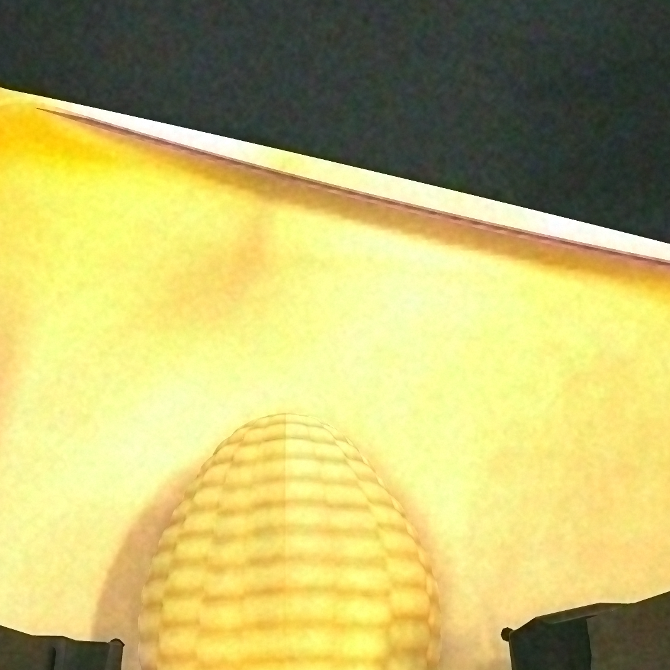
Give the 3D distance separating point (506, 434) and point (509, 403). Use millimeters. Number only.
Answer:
6
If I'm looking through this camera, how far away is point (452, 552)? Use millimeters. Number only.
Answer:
139
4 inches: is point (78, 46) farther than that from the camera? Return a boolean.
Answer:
true
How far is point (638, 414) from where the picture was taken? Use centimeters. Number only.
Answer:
15.3
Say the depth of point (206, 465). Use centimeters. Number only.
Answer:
11.6
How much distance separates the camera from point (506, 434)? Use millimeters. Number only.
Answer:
150
